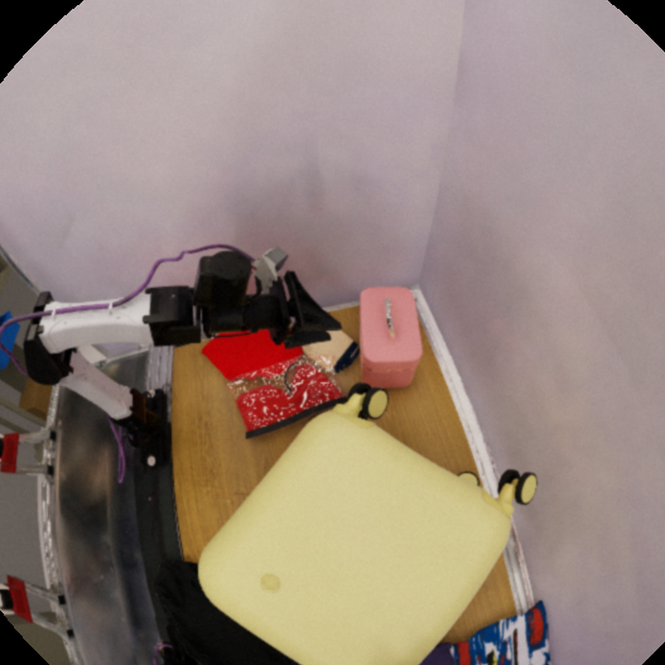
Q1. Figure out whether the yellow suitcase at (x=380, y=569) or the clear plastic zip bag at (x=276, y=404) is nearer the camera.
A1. The yellow suitcase

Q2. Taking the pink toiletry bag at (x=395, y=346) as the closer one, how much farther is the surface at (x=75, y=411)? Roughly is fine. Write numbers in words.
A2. Ten centimetres

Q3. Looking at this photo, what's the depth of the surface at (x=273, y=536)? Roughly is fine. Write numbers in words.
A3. Thirty-three centimetres

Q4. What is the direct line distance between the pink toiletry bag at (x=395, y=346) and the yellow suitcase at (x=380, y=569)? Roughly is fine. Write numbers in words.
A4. Forty-one centimetres

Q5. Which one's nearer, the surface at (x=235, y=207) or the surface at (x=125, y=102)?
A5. The surface at (x=125, y=102)

